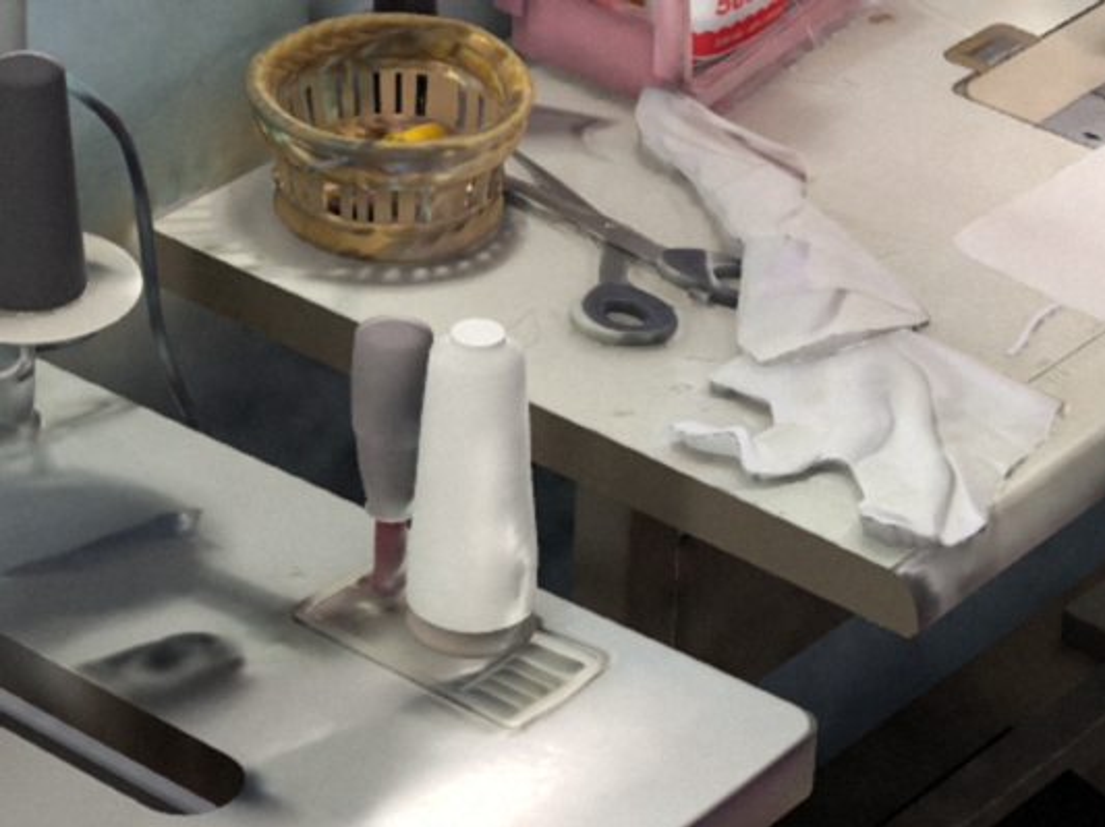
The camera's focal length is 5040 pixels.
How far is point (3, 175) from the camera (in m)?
2.439
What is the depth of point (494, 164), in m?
2.736
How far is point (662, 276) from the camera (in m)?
2.750
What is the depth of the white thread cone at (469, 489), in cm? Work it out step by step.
Actual size ≈ 5.8 cm
Opposite edges: (414, 489), (532, 489)
Apparent size = 532 - 414 = 118 px
Distance = focal length · actual size / apparent size = 5040 · 5.8 / 118 = 247.7 cm
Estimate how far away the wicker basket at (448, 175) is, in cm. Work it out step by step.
Actual size ≈ 14.2 cm
Opposite edges: (259, 137), (521, 137)
Apparent size = 521 - 259 = 262 px
Distance = focal length · actual size / apparent size = 5040 · 14.2 / 262 = 273.2 cm
